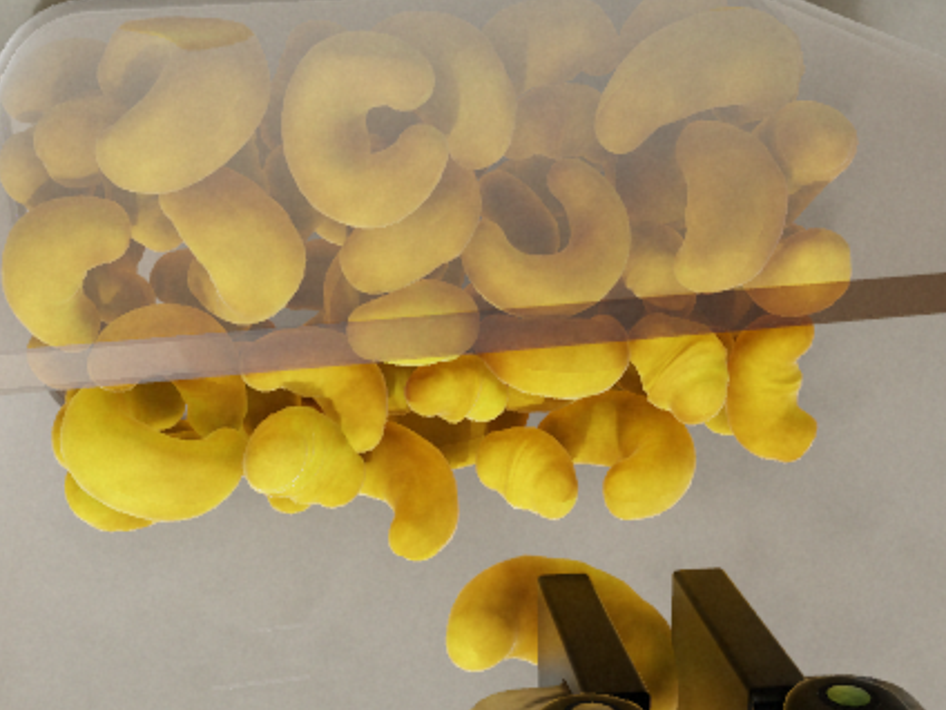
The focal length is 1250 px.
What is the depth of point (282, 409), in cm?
22.9
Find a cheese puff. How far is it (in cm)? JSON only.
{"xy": [112, 429], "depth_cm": 20.8}
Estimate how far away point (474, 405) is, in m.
0.23
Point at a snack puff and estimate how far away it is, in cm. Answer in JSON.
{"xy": [534, 463], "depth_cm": 23.1}
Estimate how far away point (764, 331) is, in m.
0.23
